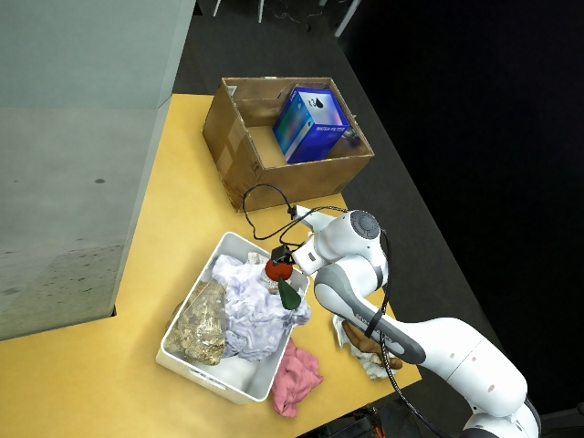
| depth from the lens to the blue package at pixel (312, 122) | 1.4 metres |
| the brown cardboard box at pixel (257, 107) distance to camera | 1.5 metres |
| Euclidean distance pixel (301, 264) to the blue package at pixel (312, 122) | 0.7 metres |
